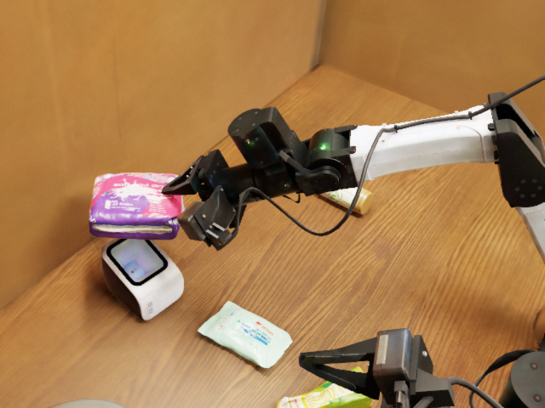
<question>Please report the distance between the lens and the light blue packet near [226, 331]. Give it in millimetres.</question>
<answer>The light blue packet near [226, 331] sits about 1067 millimetres away.</answer>
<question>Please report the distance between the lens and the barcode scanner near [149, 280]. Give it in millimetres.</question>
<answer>The barcode scanner near [149, 280] sits about 1083 millimetres away.</answer>
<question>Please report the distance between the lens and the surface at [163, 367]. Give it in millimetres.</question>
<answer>The surface at [163, 367] sits about 1036 millimetres away.</answer>
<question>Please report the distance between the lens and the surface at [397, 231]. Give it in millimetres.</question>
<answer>The surface at [397, 231] sits about 1307 millimetres away.</answer>
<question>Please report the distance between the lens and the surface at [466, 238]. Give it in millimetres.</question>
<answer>The surface at [466, 238] sits about 1310 millimetres away.</answer>
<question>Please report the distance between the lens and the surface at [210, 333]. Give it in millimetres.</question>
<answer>The surface at [210, 333] sits about 1069 millimetres away.</answer>
